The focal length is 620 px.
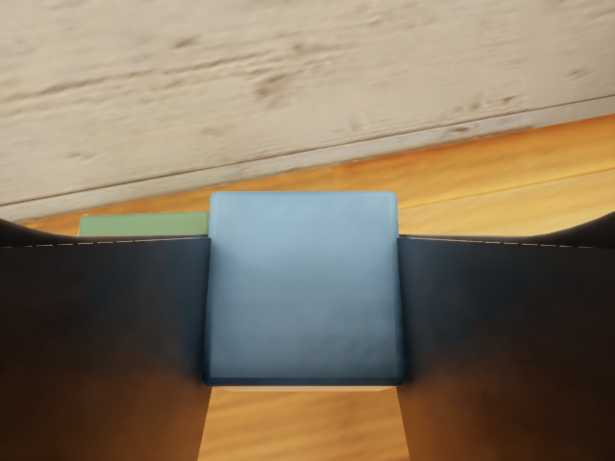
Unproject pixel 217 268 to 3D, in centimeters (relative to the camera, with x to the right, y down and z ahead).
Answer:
(-1.3, 0.6, 9.1)

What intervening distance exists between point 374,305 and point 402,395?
15 mm

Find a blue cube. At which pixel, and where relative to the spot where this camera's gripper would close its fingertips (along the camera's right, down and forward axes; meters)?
[328, 268], offset (0.005, 0.001, -0.019)

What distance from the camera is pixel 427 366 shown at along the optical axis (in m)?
0.075

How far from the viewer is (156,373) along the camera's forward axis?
0.214ft

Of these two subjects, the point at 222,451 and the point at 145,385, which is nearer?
the point at 145,385

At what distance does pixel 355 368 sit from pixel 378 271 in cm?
1.4

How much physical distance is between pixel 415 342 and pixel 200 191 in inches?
5.23

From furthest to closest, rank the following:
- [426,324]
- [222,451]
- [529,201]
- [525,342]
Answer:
[529,201]
[222,451]
[426,324]
[525,342]

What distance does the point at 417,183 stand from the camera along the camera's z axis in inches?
7.95

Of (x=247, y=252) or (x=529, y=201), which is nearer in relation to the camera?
(x=247, y=252)

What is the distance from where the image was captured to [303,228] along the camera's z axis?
0.303ft

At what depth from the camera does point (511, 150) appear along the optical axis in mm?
205

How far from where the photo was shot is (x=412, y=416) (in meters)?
0.085

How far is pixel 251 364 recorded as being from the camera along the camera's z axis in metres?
0.087

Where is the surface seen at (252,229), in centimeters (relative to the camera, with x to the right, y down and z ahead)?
(-0.8, 0.0, 9.2)

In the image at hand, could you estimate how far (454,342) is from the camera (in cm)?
6.3

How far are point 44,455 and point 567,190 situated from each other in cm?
19.3
